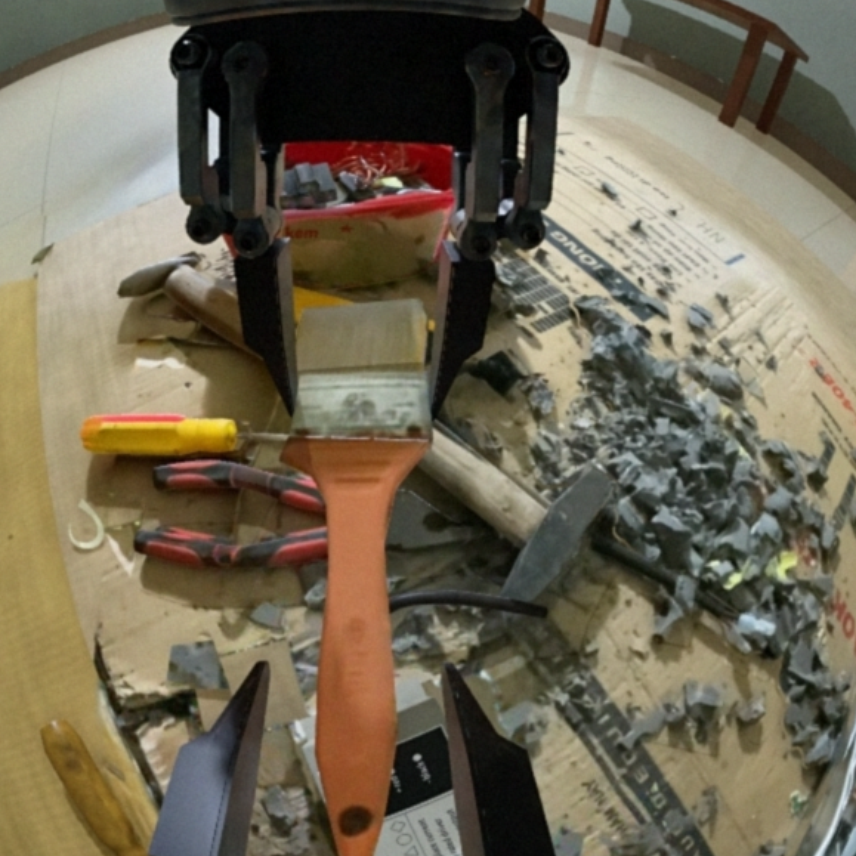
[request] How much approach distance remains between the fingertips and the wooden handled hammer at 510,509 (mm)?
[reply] 117mm forward.
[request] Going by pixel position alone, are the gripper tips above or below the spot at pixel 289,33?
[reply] In the image, the gripper tips are below the spot at pixel 289,33.
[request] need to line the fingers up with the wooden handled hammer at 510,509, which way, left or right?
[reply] It's right for the wooden handled hammer at 510,509.
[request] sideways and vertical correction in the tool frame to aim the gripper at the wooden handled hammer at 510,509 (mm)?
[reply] It's 78mm to the right and 20mm down.
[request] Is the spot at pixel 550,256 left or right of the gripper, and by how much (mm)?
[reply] It's 174mm to the right.
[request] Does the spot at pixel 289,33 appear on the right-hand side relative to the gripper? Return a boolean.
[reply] False
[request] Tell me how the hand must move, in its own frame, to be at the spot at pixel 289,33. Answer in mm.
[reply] The gripper should go 14mm to the left, 152mm up and 19mm forward.
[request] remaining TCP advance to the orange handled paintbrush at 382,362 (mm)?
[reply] About 77mm.
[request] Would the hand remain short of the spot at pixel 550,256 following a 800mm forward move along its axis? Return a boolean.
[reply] False
